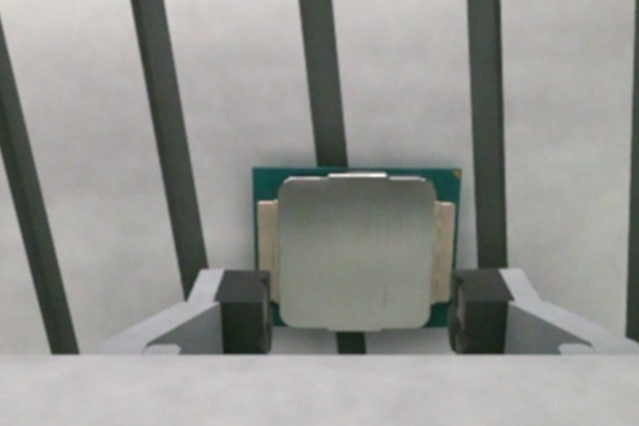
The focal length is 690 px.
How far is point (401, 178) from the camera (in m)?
0.171
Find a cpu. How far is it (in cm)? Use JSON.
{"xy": [402, 252], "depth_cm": 17.7}
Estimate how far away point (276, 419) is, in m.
0.083
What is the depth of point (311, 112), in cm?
17.7
